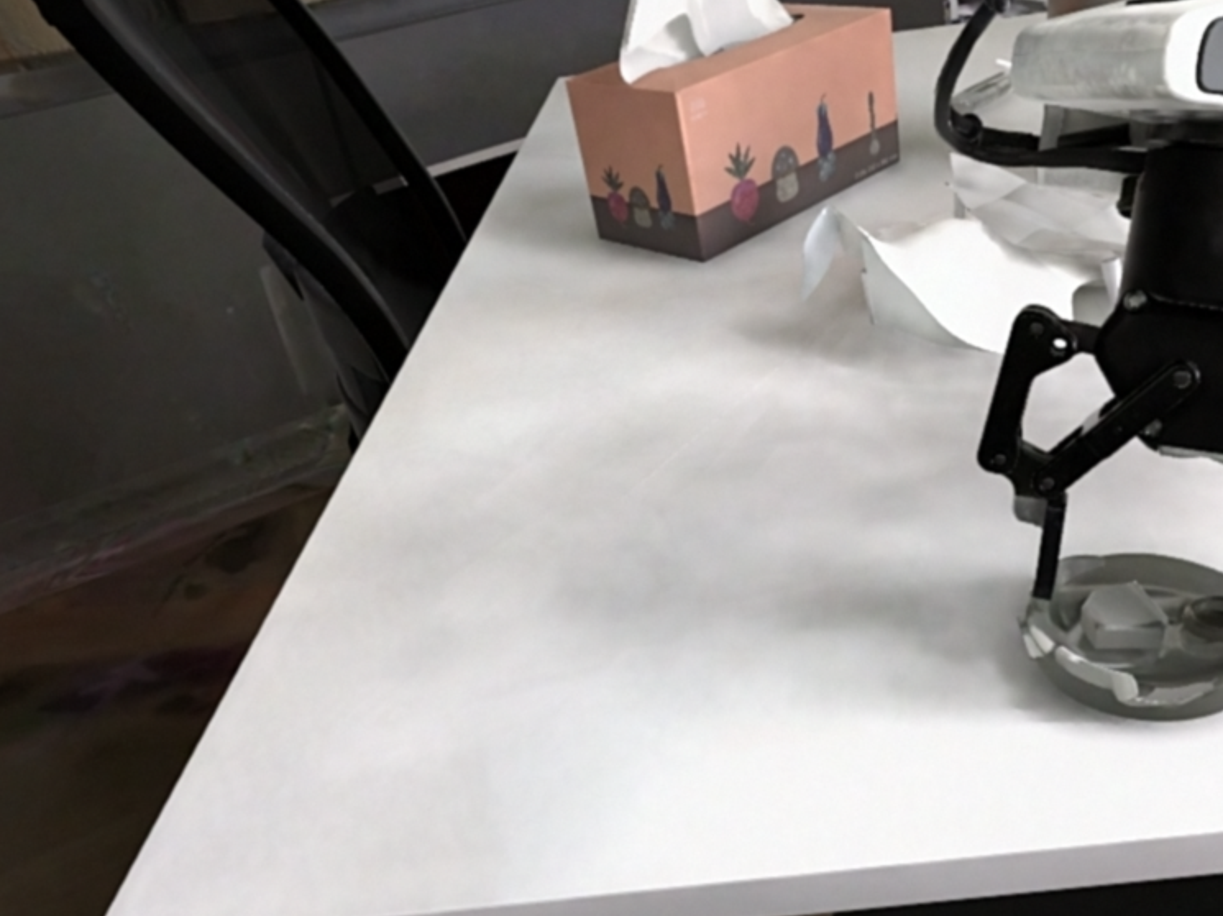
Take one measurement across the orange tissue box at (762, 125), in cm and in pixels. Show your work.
Actual size: about 26.1 cm
Opposite edges: (587, 187), (894, 80)
Apparent size = sqrt((894 - 587)^2 + (187 - 80)^2) = 325 px
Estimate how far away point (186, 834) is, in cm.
42.6
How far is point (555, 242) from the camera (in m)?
0.907
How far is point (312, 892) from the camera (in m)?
0.396
